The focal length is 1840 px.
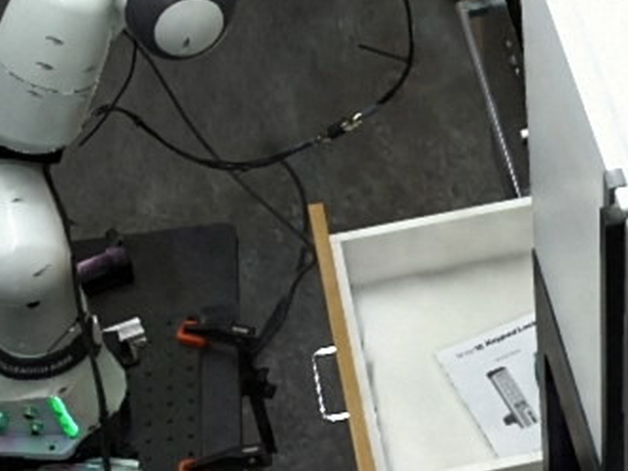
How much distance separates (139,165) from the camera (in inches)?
141.85

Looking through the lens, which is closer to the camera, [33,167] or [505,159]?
[33,167]

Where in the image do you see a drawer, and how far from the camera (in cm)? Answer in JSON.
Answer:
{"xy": [418, 267], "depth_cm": 236.1}

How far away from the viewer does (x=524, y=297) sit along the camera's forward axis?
2323mm

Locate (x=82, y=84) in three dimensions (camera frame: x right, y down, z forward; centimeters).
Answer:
(-22.8, -14.9, 183.0)

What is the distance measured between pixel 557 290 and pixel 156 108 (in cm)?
227.3

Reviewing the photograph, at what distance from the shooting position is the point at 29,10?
178.3 centimetres

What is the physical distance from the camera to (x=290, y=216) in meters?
3.458

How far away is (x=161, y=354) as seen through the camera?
7.527ft

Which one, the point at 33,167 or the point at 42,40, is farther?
the point at 33,167

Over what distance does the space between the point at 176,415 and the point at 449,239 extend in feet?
1.342

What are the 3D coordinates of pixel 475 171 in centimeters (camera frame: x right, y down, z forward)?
(30.6, -12.2, 347.1)

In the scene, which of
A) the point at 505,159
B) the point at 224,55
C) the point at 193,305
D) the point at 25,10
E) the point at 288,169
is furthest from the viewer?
the point at 224,55

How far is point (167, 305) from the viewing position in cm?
236.3

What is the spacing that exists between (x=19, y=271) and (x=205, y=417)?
0.442 metres

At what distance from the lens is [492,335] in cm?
228.6

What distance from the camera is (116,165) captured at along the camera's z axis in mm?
3611

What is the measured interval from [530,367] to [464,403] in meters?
0.094
